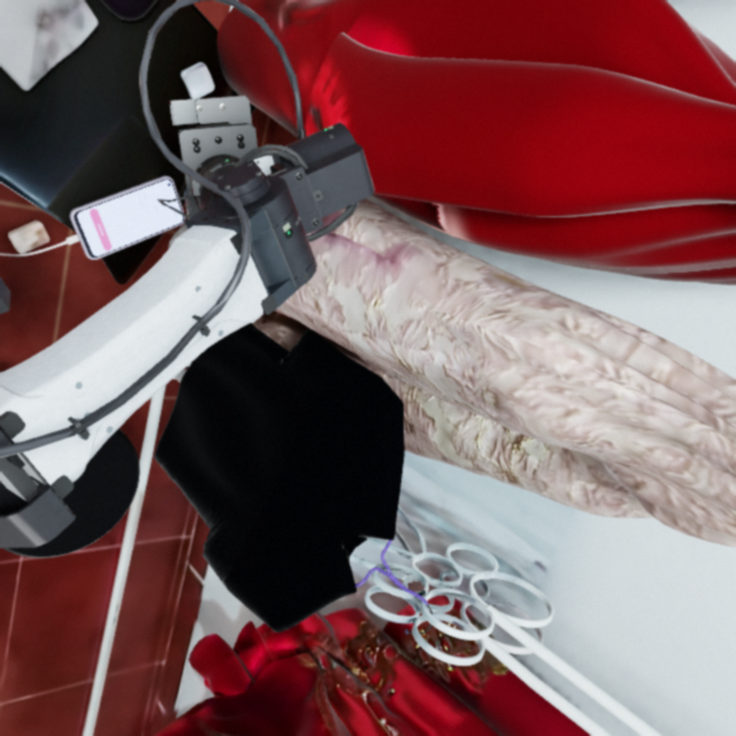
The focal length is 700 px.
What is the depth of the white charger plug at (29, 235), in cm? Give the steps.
Actual span ≈ 6.7 cm
Endpoints: (12, 244), (45, 229)
Span in pixels = √((45 − 12)² + (244 − 229)²) = 36 px
Distance = focal length × actual span / span in pixels = 700 × 6.7 / 36 = 130.3 cm
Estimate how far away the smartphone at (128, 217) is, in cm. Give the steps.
Actual span ≈ 7.9 cm
Endpoints: (118, 192), (138, 242)
Span in pixels = √((138 − 118)² + (242 − 192)²) = 54 px
Distance = focal length × actual span / span in pixels = 700 × 7.9 / 54 = 102.4 cm
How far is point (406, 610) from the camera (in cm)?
112.8
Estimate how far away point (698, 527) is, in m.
0.584
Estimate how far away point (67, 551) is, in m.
1.160
